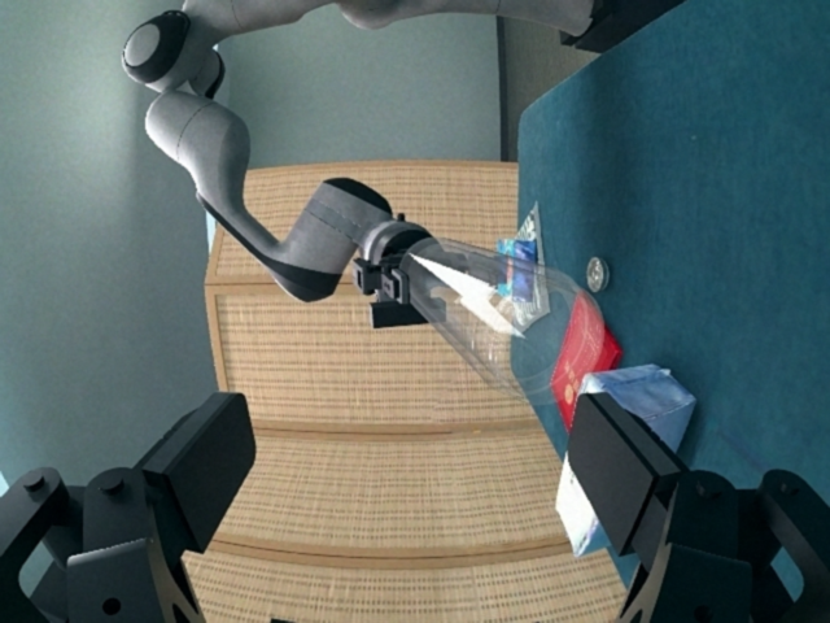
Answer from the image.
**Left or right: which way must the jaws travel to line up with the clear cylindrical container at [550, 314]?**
Right.

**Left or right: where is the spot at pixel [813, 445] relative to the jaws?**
Right.

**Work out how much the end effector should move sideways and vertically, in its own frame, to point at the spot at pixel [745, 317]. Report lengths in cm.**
28.1 centimetres to the right and 1.4 centimetres down.

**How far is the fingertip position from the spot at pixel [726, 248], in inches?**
About 13.1 inches.

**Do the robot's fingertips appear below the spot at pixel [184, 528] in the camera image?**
No.

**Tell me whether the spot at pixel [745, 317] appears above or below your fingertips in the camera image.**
Above.

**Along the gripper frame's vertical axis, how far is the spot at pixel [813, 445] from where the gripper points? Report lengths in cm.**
7.8 centimetres down.

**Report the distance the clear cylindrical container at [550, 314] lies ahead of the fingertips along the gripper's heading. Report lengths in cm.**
About 12.0 centimetres.

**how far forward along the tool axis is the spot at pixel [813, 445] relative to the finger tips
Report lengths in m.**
About 0.033 metres.

